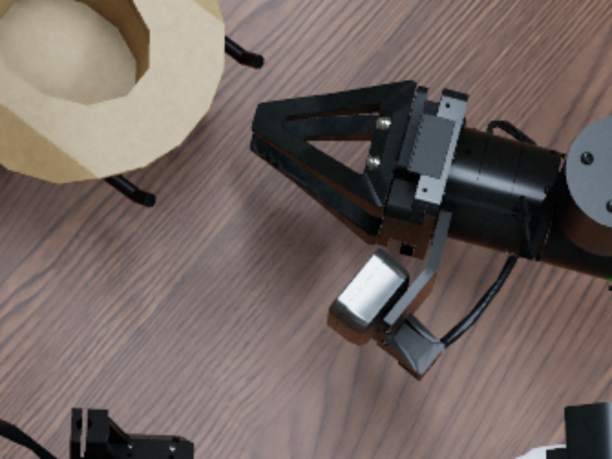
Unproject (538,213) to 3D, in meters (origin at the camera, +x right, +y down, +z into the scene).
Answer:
(0.115, -0.008, 1.476)

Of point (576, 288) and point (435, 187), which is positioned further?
point (576, 288)

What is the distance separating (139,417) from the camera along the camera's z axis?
1.583 meters

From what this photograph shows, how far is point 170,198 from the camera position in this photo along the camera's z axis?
1614mm

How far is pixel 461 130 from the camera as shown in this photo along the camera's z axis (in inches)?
58.50

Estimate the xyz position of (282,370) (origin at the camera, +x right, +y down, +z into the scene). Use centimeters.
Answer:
(-1.3, 7.5, 159.5)

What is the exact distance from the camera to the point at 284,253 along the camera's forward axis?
5.285 feet

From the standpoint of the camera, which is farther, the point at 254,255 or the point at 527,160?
the point at 254,255

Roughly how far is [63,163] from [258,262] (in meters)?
0.150

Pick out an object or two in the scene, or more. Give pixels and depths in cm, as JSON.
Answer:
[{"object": "cowboy hat", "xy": [136, 44], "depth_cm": 155.8}]

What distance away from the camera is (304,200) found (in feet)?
5.312

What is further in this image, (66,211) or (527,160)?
(66,211)

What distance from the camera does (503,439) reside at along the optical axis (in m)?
1.595

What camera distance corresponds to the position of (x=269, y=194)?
1.618 metres

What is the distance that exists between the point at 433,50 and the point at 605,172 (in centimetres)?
25.0

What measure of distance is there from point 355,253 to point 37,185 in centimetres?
17.6

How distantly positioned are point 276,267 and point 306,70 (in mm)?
113

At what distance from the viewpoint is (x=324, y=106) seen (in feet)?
4.910
